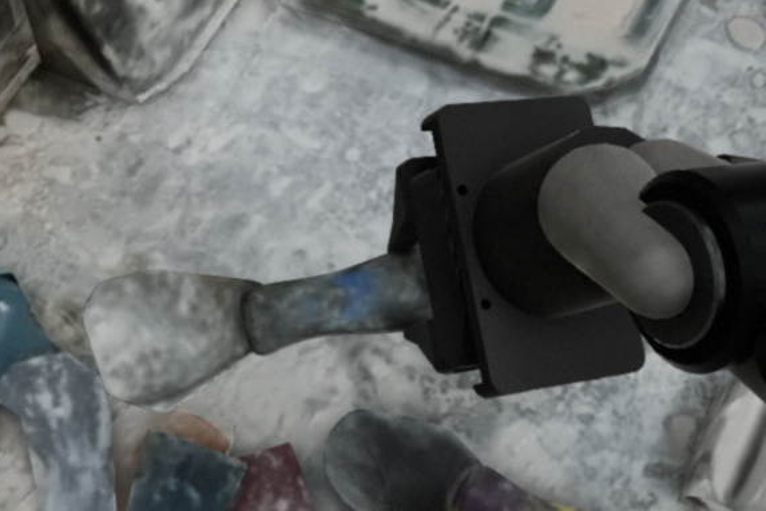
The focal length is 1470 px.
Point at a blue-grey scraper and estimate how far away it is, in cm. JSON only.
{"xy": [50, 412], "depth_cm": 72.0}
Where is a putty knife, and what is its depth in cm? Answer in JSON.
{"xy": [202, 335], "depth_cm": 61.8}
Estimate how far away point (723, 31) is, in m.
0.847
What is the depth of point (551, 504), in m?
0.673
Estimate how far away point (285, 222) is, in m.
0.786
